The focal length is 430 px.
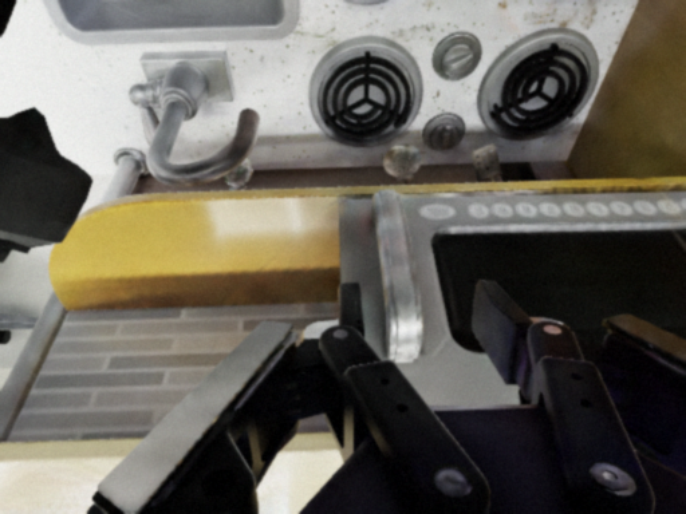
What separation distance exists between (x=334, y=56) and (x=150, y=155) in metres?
0.22

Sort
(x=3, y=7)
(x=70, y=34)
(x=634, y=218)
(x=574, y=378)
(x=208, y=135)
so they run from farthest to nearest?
(x=208, y=135) > (x=70, y=34) > (x=634, y=218) > (x=574, y=378) > (x=3, y=7)

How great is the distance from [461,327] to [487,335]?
96 millimetres

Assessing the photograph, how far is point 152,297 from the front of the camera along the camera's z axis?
39.7cm

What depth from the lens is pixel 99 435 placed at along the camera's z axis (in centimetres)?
33.1

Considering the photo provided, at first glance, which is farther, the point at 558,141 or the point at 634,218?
the point at 558,141

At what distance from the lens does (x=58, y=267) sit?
36.2 centimetres

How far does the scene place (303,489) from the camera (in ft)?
0.80

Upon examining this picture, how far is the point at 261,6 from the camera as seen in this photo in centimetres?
47.8

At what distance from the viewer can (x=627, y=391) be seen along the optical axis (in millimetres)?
114

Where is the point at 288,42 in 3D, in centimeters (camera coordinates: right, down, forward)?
(-5.9, -23.3, 46.7)

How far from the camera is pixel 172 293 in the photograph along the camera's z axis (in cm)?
39.4

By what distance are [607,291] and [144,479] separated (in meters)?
0.27

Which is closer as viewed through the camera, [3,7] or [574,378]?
[3,7]

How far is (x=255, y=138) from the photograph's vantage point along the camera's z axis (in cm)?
37.9

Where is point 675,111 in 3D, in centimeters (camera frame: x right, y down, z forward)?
(30.8, -13.5, 40.0)

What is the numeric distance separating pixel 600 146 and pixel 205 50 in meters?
0.47
